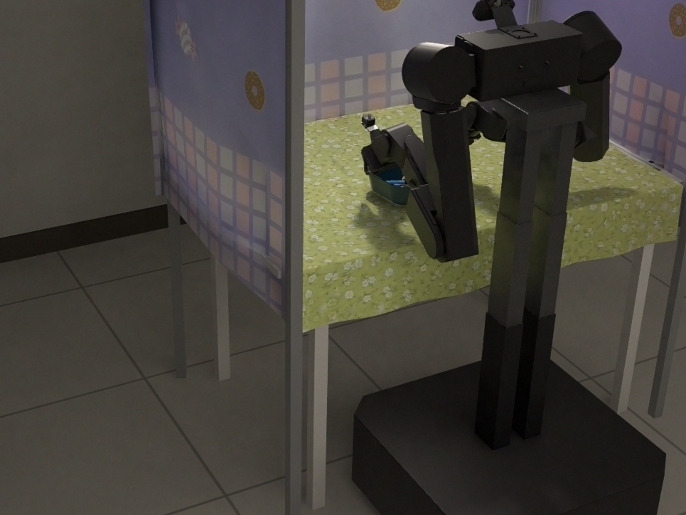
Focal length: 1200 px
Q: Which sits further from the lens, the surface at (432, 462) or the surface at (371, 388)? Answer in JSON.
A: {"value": "surface at (371, 388)"}
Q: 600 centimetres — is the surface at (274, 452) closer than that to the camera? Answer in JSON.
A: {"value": true}
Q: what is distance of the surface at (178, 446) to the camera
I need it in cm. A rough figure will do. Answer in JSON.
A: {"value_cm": 330}
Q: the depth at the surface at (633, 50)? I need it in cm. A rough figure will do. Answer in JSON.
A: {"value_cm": 328}
